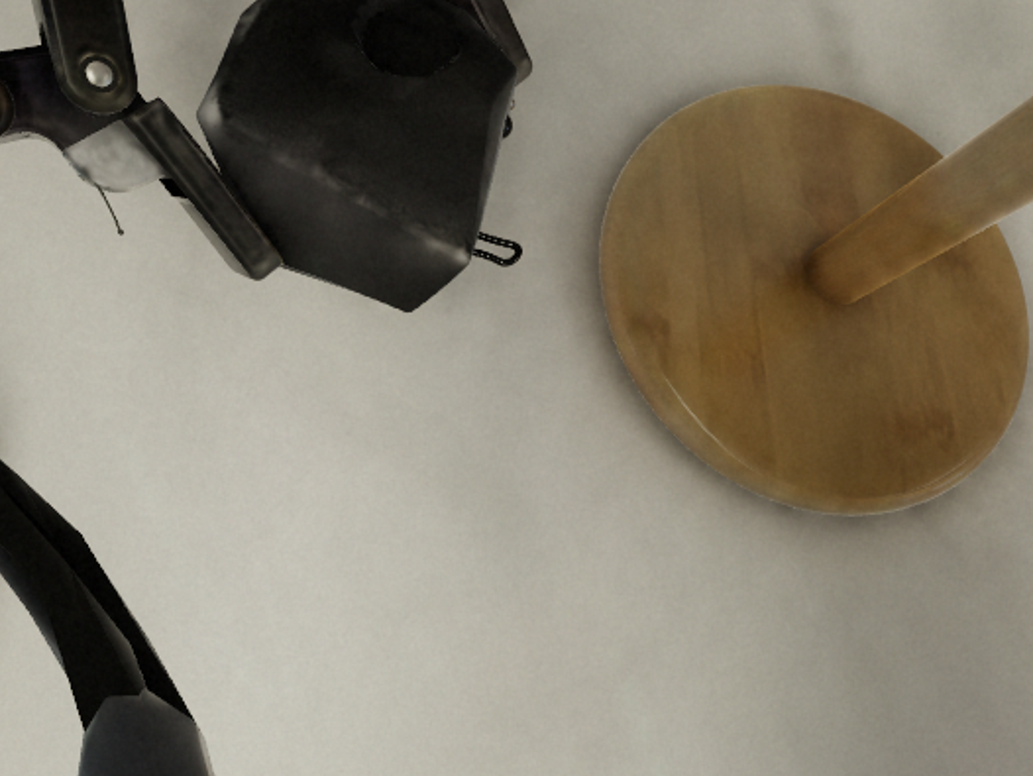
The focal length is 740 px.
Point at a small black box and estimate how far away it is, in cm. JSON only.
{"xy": [387, 101], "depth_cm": 14.1}
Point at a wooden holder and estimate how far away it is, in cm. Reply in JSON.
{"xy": [782, 352], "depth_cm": 25.0}
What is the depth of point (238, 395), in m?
0.231
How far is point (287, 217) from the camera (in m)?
0.145
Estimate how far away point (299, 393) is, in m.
0.235
